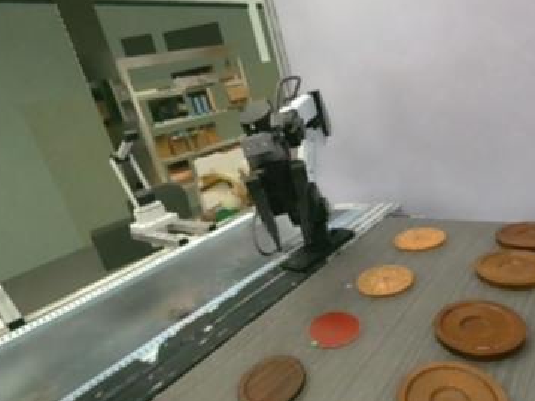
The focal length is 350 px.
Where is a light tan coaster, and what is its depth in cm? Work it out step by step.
Pixel: (398, 283)
Edges: (357, 288), (412, 274)
Size in the image = sqrt((412 - 357)^2 + (288 - 274)^2) = 57 px
Real size: about 10.0 cm
Distance from the camera = focal length * real size / size in the image = 350 * 10.0 / 57 = 61.4 cm
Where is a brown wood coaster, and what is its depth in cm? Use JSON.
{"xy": [531, 264], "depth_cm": 55.1}
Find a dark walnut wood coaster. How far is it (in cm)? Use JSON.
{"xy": [286, 377], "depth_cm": 44.9}
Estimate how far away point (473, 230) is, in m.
0.728
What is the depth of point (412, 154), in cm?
91.0
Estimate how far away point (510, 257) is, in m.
0.585
